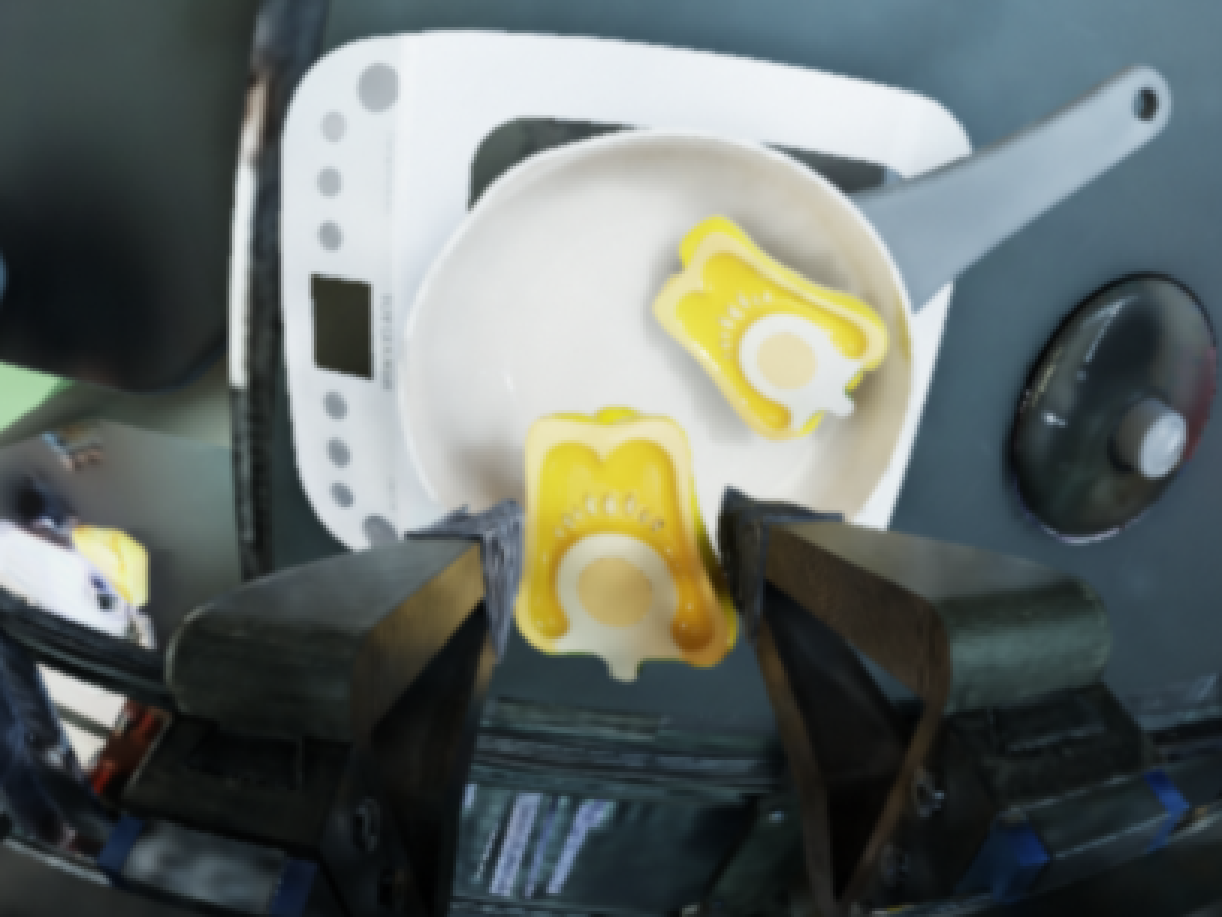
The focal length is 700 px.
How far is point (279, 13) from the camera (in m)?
0.17
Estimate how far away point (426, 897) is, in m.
0.07
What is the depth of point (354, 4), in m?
0.17
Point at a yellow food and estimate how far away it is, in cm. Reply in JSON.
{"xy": [782, 336], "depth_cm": 14.9}
